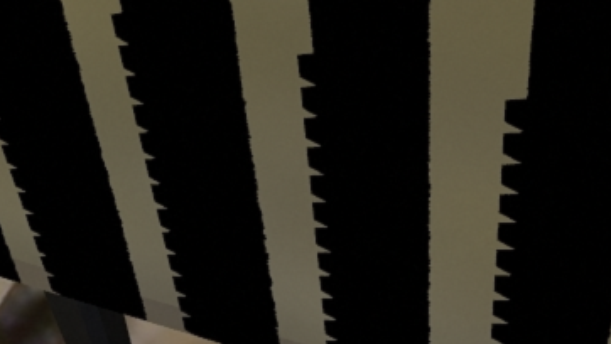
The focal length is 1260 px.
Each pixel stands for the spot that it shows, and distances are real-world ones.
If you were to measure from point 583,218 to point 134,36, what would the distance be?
0.237 metres

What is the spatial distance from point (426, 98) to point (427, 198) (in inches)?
2.63

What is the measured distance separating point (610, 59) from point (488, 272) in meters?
0.185

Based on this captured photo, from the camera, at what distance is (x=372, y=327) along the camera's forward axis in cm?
72.5

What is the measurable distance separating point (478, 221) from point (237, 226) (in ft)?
0.458

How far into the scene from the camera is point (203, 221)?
71.7 cm

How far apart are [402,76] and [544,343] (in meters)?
0.185

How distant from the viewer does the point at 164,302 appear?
829 mm

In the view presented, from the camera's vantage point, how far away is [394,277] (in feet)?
2.241

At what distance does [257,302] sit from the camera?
0.753 meters

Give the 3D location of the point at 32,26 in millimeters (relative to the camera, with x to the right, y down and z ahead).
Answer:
(-142, -76, 655)

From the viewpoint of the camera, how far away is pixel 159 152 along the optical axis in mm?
688

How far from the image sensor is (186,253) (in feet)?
2.449

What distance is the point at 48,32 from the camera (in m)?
0.654

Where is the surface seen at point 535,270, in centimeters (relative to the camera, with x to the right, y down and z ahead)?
(11.6, 5.0, 63.3)

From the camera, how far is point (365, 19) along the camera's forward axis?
56.1 centimetres

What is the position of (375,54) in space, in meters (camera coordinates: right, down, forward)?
(0.032, -0.053, 0.573)
